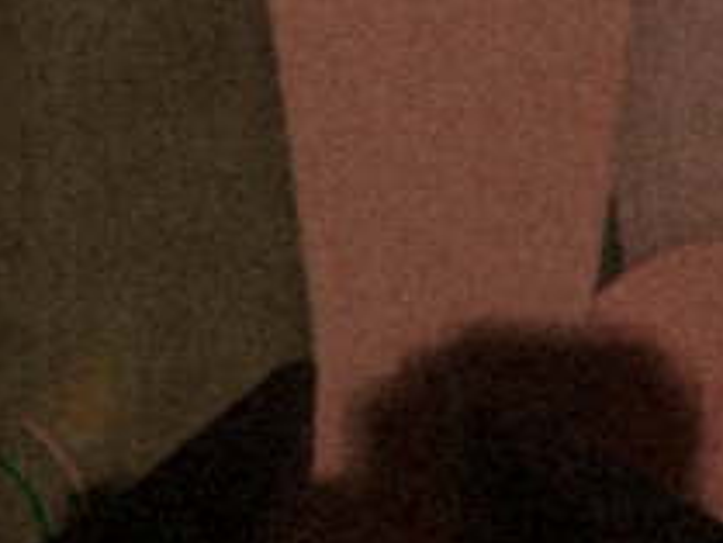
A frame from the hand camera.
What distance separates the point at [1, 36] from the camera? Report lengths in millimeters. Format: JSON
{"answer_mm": 146}
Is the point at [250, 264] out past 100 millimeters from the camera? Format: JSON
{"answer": true}
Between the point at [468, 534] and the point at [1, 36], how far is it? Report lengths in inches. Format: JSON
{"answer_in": 4.7}
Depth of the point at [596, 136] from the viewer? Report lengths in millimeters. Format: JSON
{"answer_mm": 158}
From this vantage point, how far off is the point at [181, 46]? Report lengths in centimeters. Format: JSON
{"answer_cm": 15.0}
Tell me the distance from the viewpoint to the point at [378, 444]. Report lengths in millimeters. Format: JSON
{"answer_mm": 175}
